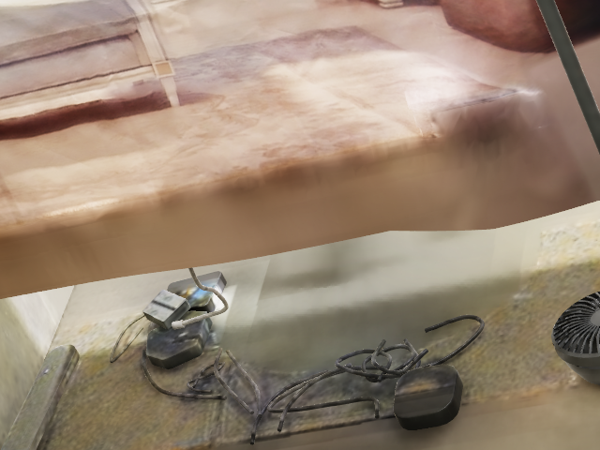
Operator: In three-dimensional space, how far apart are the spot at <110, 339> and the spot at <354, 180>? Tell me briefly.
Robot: About 1.52 m.
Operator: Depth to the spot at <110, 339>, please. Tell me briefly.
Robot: Approximately 4.45 m.
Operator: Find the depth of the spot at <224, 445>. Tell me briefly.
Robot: Estimated at 4.03 m.
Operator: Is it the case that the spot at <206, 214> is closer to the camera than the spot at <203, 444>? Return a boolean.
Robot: True
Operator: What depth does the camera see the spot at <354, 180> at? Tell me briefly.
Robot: Around 3.04 m.
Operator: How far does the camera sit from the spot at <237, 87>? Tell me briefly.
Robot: It's roughly 3.02 m from the lens.
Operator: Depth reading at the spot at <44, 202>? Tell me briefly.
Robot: That's 3.19 m.
